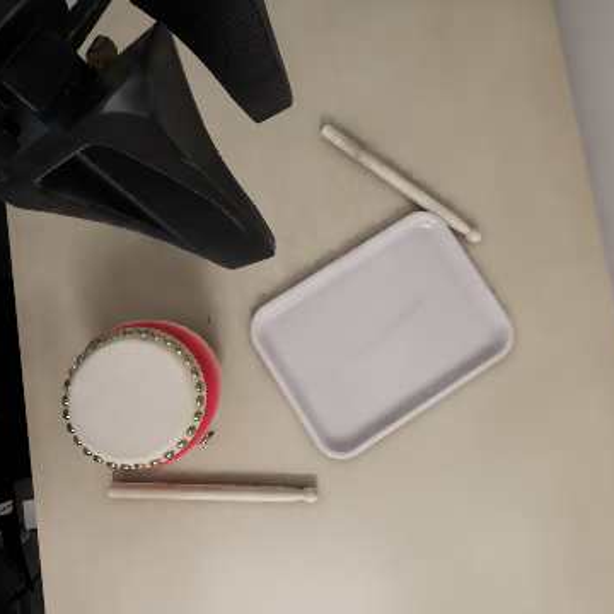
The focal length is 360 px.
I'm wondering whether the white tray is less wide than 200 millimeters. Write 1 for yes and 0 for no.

0

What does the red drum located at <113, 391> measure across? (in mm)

About 133 millimeters.

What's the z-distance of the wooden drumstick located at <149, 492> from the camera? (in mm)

The depth is 387 millimeters.

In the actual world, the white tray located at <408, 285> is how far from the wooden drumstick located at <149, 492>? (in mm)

~370 millimeters

